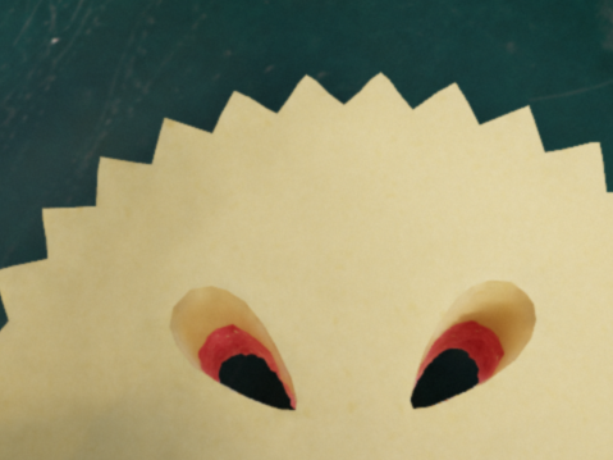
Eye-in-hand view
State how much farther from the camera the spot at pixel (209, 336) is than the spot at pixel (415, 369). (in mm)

23mm.

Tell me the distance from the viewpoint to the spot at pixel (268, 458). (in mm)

86mm.

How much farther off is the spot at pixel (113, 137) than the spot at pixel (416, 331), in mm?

101mm.

